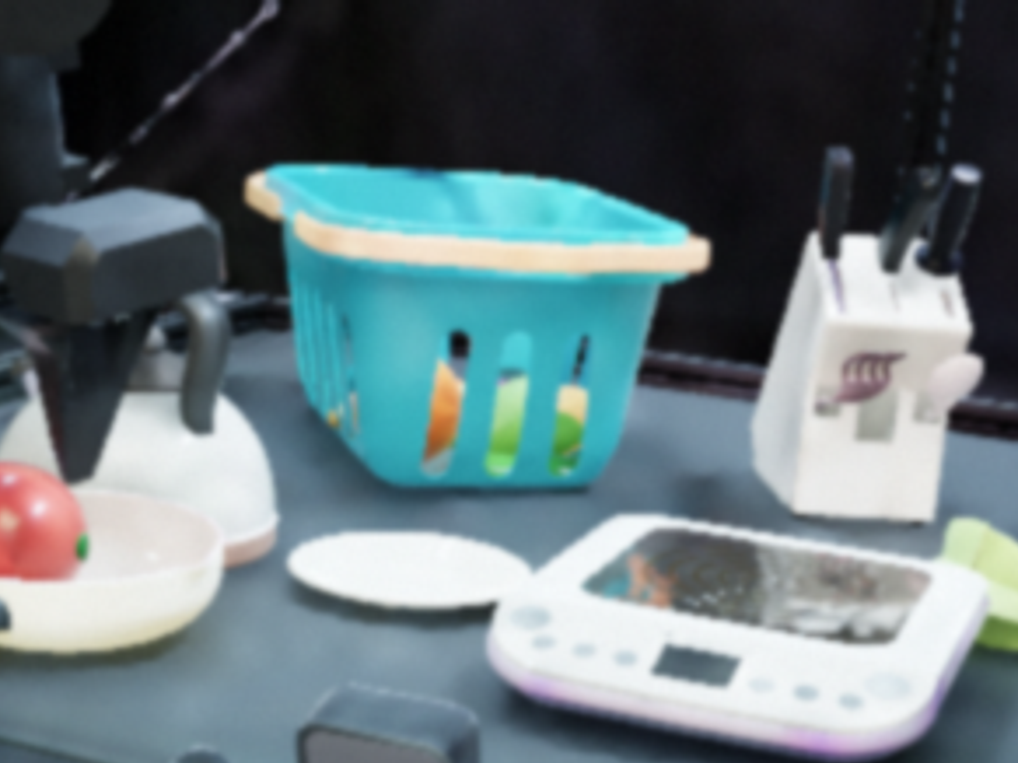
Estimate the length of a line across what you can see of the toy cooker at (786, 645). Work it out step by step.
True span ≈ 15.7 cm
Opposite edges: (504, 597), (954, 674)
Apparent span = sqrt((954 - 504)^2 + (674 - 597)^2) = 457 px
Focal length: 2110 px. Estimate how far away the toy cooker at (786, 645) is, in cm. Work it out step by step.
Depth = focal length * true span / apparent span = 2110 * 15.7 / 457 = 72.5 cm
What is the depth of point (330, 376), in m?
1.056
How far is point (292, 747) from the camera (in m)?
0.678
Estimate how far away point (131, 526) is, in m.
0.824
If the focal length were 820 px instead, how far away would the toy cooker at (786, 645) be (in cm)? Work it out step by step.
Depth = focal length * true span / apparent span = 820 * 15.7 / 457 = 28.2 cm
